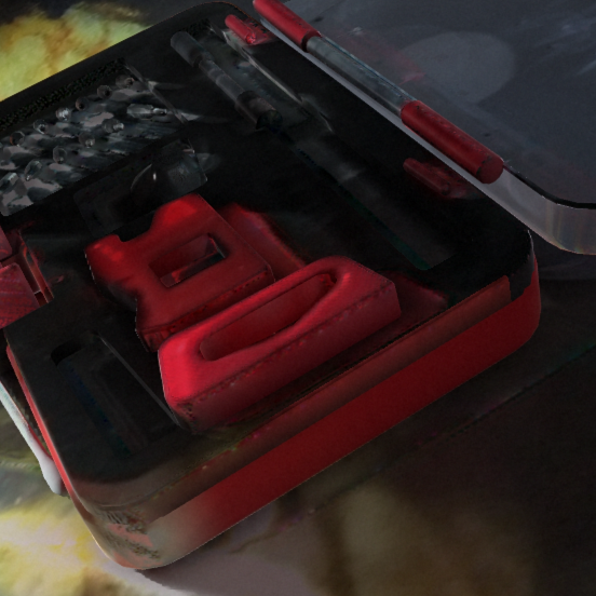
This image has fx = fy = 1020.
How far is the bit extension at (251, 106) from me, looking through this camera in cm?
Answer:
25.8 cm
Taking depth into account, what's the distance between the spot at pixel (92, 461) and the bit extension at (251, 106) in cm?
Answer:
10.7 cm
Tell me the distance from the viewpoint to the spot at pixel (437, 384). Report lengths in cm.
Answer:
20.5 cm
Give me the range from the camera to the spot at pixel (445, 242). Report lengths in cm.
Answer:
21.5 cm
